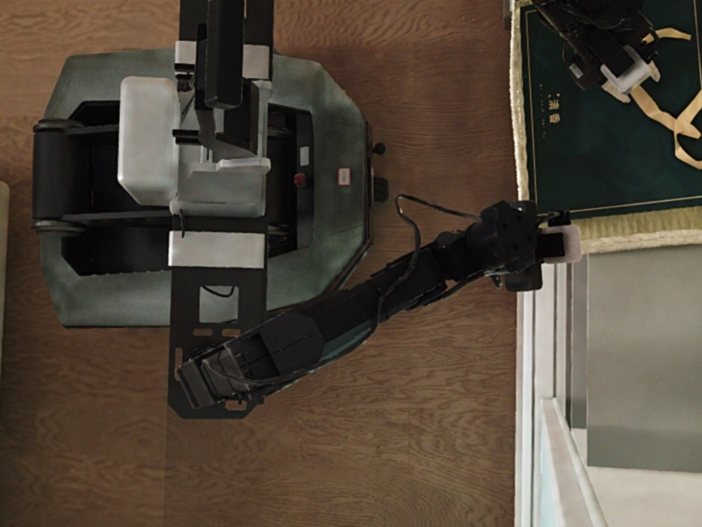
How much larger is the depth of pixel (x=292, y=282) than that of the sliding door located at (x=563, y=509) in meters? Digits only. 0.91
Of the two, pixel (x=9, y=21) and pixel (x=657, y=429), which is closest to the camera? pixel (x=657, y=429)
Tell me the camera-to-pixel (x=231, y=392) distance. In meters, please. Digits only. 1.03
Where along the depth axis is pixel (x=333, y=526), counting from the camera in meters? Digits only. 1.76
